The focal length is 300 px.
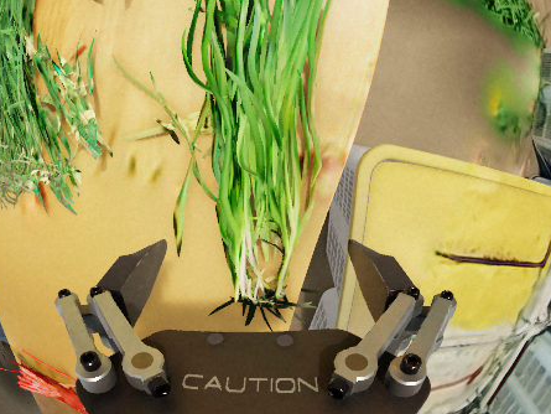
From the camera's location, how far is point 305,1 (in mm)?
200

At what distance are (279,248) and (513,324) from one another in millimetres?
909

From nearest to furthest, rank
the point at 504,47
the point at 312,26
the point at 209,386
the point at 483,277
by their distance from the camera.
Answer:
the point at 209,386
the point at 312,26
the point at 483,277
the point at 504,47

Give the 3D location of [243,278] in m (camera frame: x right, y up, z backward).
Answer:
(-0.028, -0.062, -0.260)

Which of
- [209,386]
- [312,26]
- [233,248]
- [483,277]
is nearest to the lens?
[209,386]

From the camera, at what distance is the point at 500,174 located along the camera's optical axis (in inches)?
20.32

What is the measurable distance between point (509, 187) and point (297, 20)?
0.62 metres

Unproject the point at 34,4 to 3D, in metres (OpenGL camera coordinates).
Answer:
(-0.233, 0.195, -0.179)

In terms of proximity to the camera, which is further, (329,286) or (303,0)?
(329,286)

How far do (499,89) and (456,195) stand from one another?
62.2 centimetres

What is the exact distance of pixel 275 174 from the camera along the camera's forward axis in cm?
25.0

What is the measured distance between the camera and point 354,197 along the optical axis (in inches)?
21.23

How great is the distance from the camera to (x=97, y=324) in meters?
0.10

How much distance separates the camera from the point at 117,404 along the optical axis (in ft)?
0.18

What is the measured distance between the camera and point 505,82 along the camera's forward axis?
79.0 cm

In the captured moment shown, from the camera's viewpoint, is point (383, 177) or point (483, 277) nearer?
point (383, 177)

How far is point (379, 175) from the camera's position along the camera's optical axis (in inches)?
20.78

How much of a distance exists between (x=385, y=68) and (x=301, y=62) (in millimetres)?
704

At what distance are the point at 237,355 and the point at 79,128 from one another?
24.3 centimetres

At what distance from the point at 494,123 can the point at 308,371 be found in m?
1.13

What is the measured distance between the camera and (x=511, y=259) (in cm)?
58.8

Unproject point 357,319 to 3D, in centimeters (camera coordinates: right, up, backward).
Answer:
(18.7, -25.5, -64.3)

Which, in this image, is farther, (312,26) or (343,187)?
(343,187)
